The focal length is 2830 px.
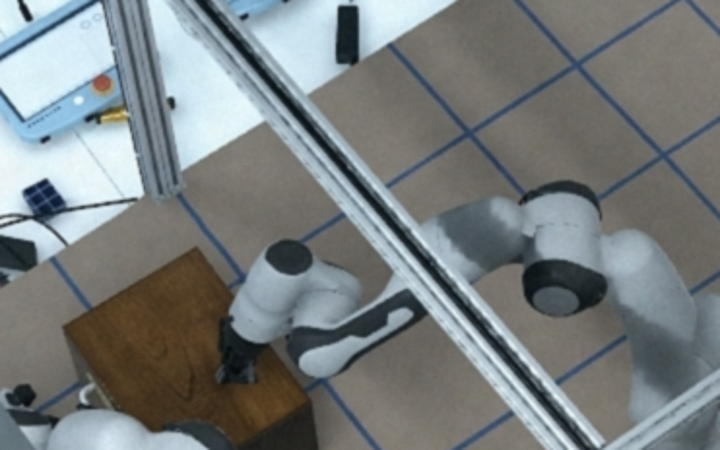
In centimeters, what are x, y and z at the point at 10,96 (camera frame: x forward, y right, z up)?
(511.3, -63.3, 23.4)

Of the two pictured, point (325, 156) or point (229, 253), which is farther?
point (229, 253)

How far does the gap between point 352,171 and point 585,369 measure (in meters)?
0.965

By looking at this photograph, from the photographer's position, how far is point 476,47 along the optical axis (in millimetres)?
5049

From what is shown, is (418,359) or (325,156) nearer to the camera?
(325,156)

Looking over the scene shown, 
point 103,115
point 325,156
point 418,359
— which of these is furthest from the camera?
point 103,115

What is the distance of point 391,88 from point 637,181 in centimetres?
47.1

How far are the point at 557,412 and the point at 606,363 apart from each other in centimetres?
105.0

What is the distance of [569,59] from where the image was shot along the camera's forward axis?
5027 mm

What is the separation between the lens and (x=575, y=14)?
5074 mm

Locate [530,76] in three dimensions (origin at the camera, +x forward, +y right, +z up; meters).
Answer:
(5.013, 0.302, 0.263)

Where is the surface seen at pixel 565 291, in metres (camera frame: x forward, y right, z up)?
(4.058, 0.295, -0.096)

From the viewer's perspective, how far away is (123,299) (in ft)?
15.066

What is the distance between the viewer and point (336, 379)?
4736 millimetres

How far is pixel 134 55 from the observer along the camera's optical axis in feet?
14.871

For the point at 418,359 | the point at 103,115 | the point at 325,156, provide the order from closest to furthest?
the point at 325,156 < the point at 418,359 < the point at 103,115

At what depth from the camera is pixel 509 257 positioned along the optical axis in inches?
161.91

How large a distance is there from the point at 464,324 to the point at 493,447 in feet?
3.008

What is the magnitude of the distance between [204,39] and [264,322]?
1.676 feet

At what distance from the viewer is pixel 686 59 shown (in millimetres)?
5015

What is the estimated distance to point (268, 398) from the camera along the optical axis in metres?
4.490

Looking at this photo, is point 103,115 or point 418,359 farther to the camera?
point 103,115

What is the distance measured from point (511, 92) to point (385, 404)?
648 millimetres
